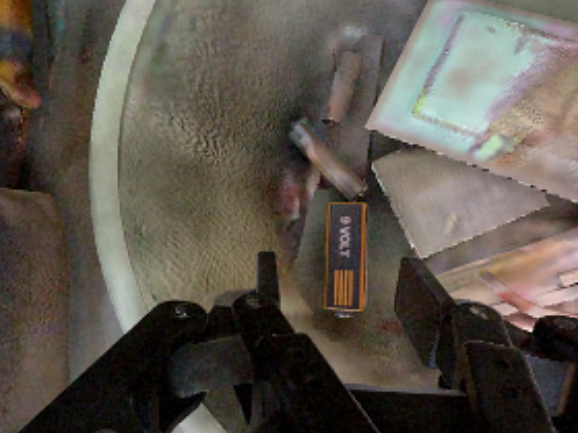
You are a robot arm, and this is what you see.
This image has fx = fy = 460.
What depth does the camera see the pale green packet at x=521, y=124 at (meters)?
0.187 meters
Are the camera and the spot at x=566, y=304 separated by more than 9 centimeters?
Yes
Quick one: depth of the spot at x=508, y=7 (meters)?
0.213 meters
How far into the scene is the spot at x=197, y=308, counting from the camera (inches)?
4.5 inches
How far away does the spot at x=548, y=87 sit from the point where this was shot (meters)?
0.192 meters
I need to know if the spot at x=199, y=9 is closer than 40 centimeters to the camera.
Yes
